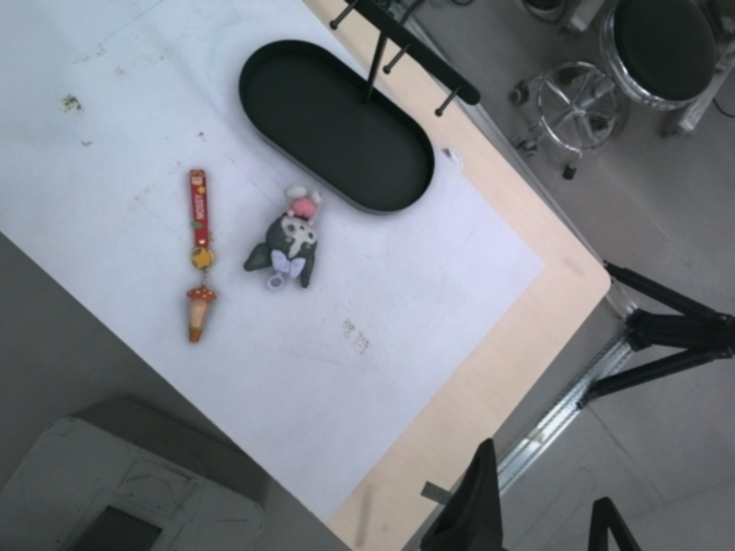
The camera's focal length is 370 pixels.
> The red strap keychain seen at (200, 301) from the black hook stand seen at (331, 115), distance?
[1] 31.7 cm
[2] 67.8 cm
1
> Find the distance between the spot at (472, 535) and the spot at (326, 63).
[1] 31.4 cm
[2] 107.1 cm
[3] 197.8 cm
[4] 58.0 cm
4
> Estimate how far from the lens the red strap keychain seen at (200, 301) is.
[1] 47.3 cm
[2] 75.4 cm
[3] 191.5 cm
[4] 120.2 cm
1
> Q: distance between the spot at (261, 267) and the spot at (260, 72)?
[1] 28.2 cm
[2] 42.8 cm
1
